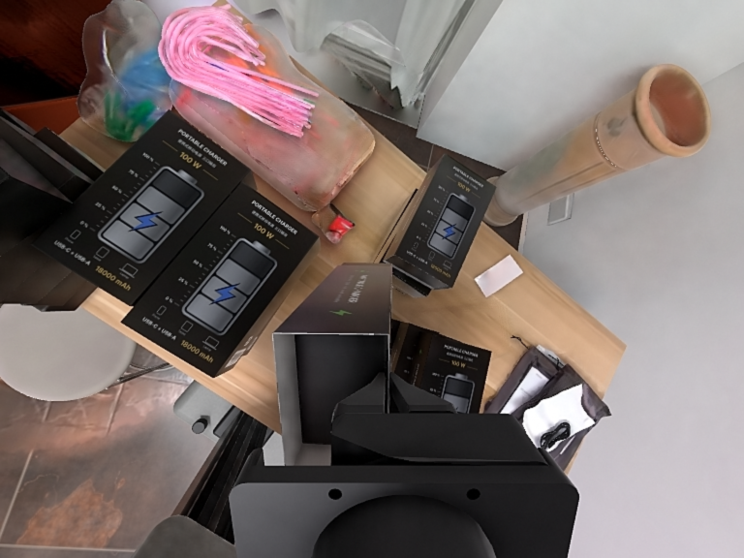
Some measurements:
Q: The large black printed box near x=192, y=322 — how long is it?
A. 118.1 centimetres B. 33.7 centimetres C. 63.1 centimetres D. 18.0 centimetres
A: D
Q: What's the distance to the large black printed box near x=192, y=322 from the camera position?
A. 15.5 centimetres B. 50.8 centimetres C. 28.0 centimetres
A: C
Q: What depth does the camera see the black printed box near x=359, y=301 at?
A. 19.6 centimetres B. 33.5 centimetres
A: A
